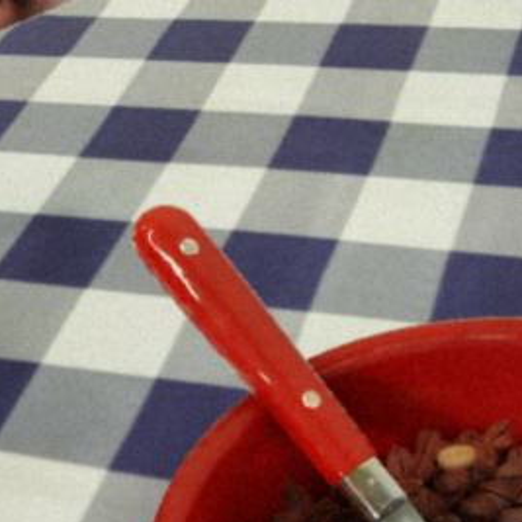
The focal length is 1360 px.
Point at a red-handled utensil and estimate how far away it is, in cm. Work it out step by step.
Position in the image: (219, 290)
Edges: (274, 417), (321, 379)
Span in pixels = √((321 - 274)² + (417 - 379)²) = 60 px
Real span ≈ 1.5 cm
Distance = focal length × real span / span in pixels = 1360 × 1.5 / 60 = 34.0 cm
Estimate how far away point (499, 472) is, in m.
0.345
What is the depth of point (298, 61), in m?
0.603
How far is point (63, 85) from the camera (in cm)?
61.6
